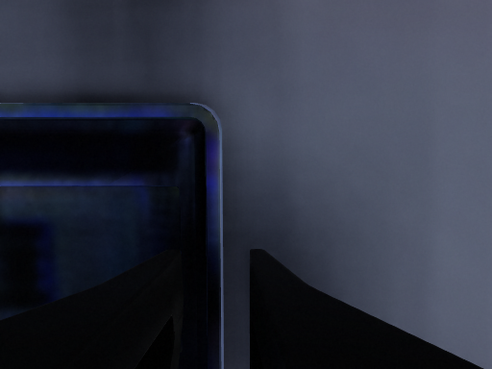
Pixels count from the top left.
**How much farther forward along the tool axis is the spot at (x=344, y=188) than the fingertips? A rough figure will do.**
about 2 cm

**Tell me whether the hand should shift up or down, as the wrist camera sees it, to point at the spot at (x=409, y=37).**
up

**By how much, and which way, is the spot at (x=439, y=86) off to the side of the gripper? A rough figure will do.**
5 cm to the right

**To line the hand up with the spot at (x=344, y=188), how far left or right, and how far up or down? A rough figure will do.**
3 cm to the right / 1 cm up

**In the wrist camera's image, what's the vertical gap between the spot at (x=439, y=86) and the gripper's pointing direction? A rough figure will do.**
3 cm up

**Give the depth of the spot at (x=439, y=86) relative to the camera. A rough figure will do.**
about 12 cm

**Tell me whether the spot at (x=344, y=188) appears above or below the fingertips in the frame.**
above

